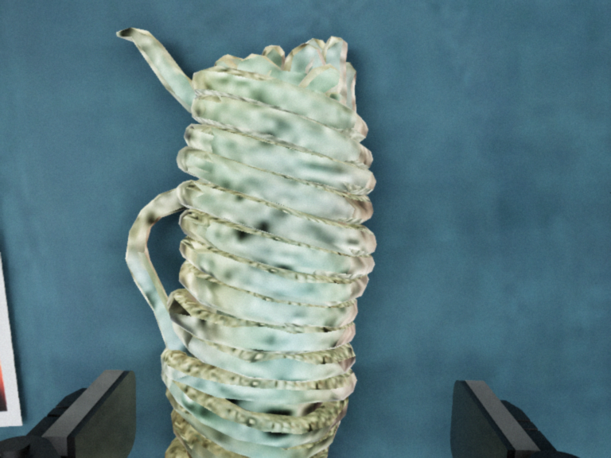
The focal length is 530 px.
### Before grasping the surface at 9,345, does the gripper need to go left? True or false?
True.

### Is the separation between the surface at 5,408 and the tool tip below 5 cm? True or false?
False.

### In the direction the gripper is pointing, how far off is the surface at 5,357? (in cm)
1.4 cm.

